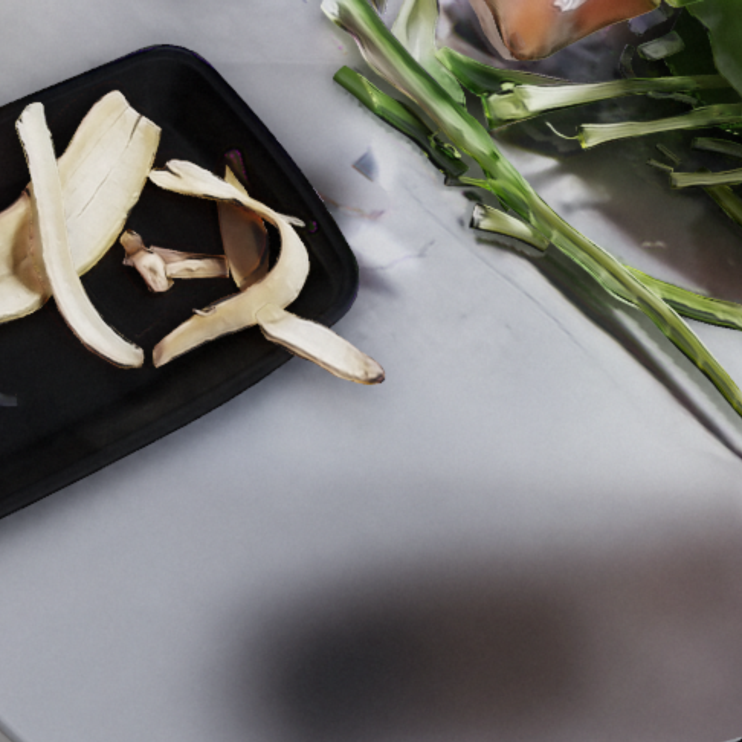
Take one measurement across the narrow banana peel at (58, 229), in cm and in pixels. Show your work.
True size ≈ 9.7 cm
Edge pixels: (15, 122), (114, 364)
Size in the image = √((114 - 15)² + (364 - 122)²) = 261 px
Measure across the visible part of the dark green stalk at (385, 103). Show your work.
True size ≈ 6.8 cm
Edge pixels: (342, 66), (466, 173)
Size in the image = √((466 - 342)² + (173 - 66)²) = 164 px
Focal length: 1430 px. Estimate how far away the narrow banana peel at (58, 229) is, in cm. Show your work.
Distance from the camera = focal length · true size / size in the image = 1430 · 9.7 / 261 = 53.1 cm
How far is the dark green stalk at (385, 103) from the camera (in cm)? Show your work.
Distance from the camera = focal length · true size / size in the image = 1430 · 6.8 / 164 = 59.3 cm
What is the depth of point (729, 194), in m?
0.574
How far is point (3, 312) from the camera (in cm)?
51.7
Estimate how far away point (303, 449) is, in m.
0.518
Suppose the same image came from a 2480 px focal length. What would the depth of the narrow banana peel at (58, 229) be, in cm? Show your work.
Distance from the camera = focal length · true size / size in the image = 2480 · 9.7 / 261 = 92.2 cm
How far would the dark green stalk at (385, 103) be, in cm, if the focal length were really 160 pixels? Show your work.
Distance from the camera = focal length · true size / size in the image = 160 · 6.8 / 164 = 6.6 cm
